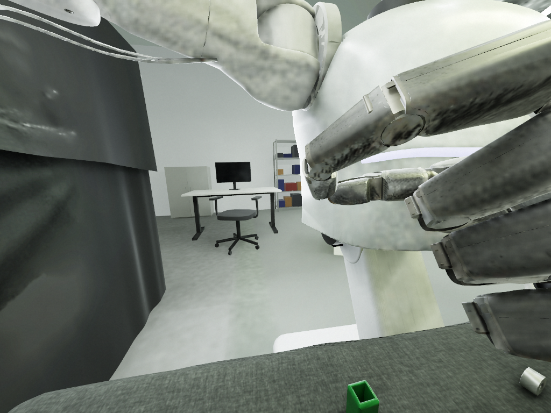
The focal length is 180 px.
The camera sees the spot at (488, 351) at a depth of 10 inches.
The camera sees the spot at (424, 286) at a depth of 16 inches.
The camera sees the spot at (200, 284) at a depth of 68 inches.
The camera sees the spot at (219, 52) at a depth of 9 inches.
